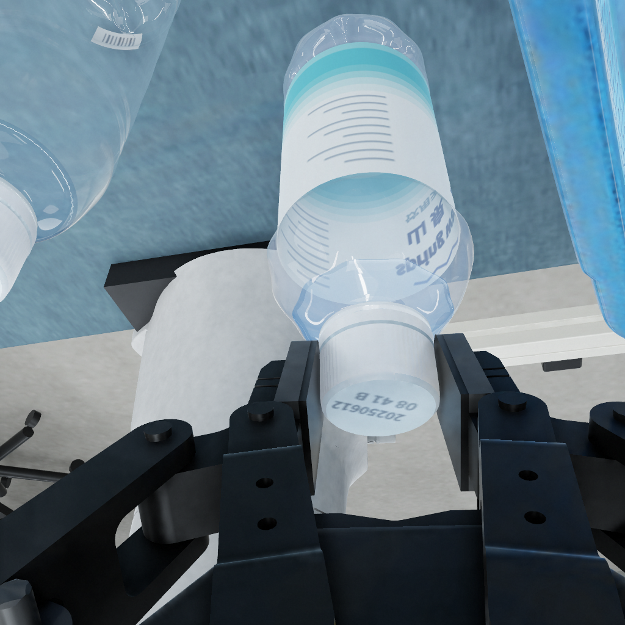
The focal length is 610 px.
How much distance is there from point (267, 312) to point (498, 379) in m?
0.214

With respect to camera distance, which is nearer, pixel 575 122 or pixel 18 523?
pixel 18 523

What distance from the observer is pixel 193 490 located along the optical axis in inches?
4.31

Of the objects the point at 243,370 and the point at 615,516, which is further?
the point at 243,370

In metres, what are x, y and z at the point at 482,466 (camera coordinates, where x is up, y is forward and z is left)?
(-0.021, 0.085, -0.024)

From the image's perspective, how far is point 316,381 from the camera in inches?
5.73

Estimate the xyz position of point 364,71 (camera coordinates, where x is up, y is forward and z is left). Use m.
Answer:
(0.078, 0.199, -0.017)

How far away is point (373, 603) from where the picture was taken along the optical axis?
7.1 centimetres

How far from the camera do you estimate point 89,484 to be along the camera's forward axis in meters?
0.097

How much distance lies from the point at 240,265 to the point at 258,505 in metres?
0.277

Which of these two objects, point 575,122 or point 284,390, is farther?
point 575,122

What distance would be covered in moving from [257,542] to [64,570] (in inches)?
1.26

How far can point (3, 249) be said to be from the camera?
143mm

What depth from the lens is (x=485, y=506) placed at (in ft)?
0.251

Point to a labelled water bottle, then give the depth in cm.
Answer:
(418, 248), 15.5 cm

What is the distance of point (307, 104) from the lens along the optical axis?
200mm

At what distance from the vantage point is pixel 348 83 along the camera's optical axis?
0.195 m
